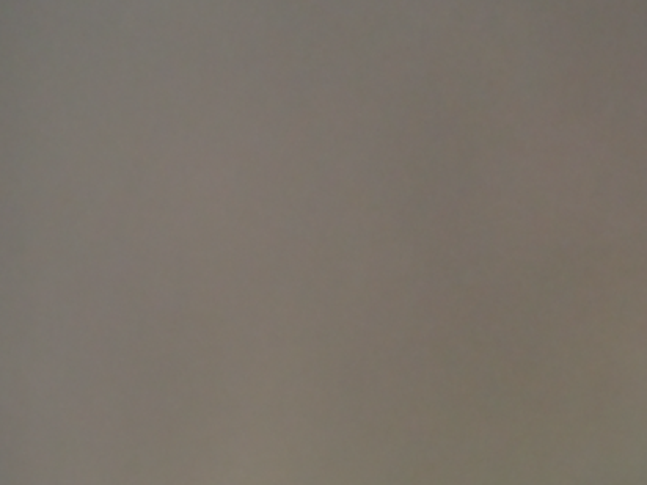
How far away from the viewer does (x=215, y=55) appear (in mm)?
815

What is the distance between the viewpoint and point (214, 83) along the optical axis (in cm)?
81.4

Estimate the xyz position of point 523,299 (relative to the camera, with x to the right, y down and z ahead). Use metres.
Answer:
(0.153, 0.043, 1.009)

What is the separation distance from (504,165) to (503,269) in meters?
0.078

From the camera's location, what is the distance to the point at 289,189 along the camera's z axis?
0.855 metres

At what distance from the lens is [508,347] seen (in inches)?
39.30

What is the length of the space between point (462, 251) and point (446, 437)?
135 mm

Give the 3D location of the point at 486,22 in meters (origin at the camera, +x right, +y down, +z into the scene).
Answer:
(0.119, -0.161, 0.973)

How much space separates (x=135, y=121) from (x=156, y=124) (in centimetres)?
1.4

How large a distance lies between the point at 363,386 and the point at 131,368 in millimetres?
186

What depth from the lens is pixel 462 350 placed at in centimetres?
96.5

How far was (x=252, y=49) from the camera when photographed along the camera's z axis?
833mm

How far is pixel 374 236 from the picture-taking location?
904 mm

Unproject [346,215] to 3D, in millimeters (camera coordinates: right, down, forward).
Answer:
(15, -18, 887)

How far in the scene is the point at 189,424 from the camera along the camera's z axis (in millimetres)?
807

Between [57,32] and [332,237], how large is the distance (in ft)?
0.758

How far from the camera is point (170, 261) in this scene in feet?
2.612

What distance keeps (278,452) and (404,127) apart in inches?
9.45
